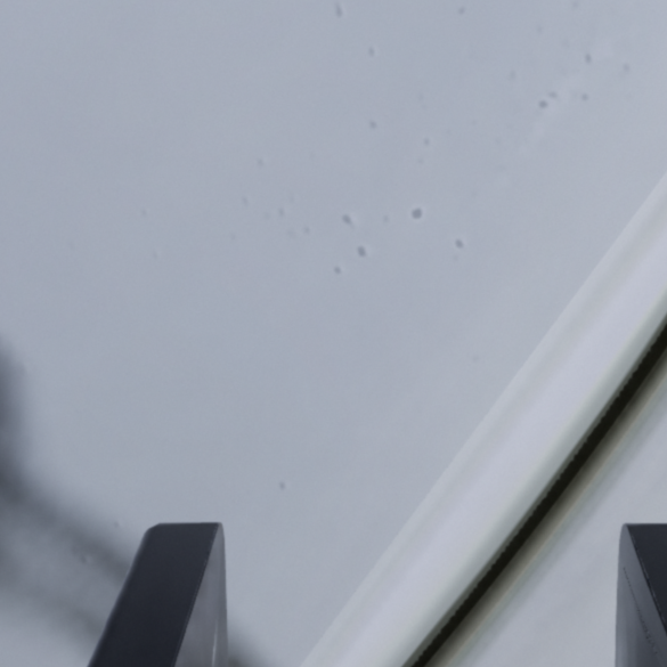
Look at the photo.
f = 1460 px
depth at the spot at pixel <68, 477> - 0.30 m
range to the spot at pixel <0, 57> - 0.28 m
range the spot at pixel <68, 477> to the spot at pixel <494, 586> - 0.10 m
